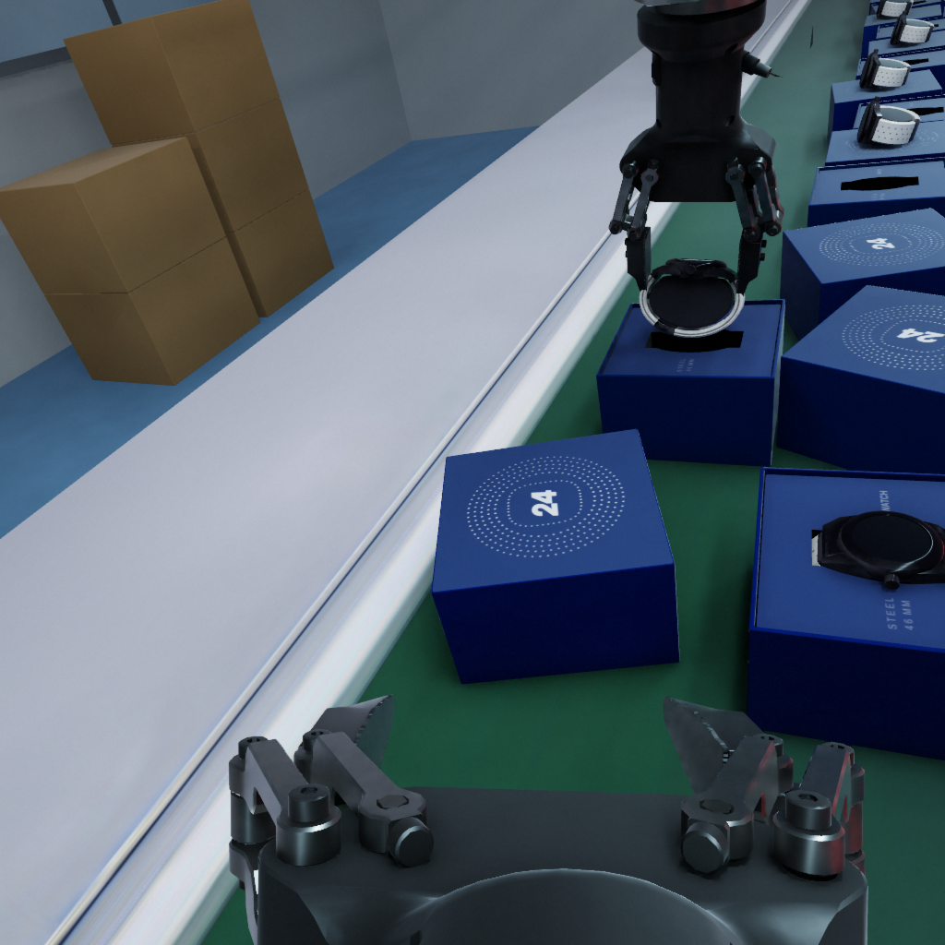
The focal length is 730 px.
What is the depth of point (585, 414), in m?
0.630
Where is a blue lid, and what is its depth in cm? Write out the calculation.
Pixel: (507, 606)
Edges: (433, 568), (669, 544)
Size in pixels = √((669 − 433)² + (568 − 544)²) = 237 px
Physical size ≈ 12.5 cm
Distance from the camera = focal length × physical size ÷ size in pixels = 730 × 12.5 ÷ 237 = 38.5 cm
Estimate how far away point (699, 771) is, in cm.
18.2
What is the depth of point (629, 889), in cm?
8.4
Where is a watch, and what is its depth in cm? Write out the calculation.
Pixel: (712, 299)
Edges: (639, 298), (744, 298)
Size in pixels = 744 − 639 = 105 px
Physical size ≈ 7.3 cm
Distance from the camera = focal length × physical size ÷ size in pixels = 730 × 7.3 ÷ 105 = 50.8 cm
